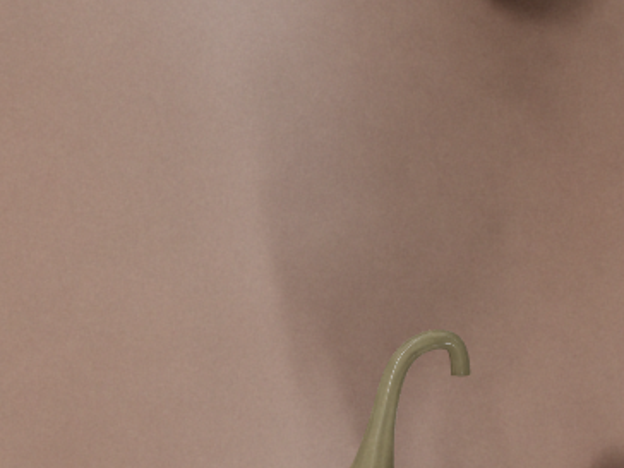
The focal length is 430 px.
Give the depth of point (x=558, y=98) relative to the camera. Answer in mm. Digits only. 252
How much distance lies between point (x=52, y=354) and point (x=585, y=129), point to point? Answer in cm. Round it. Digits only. 36
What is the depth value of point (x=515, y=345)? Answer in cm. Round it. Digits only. 23
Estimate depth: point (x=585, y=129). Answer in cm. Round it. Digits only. 25
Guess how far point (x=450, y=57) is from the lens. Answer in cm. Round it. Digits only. 27
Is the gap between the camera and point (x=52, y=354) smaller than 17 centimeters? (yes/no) No.
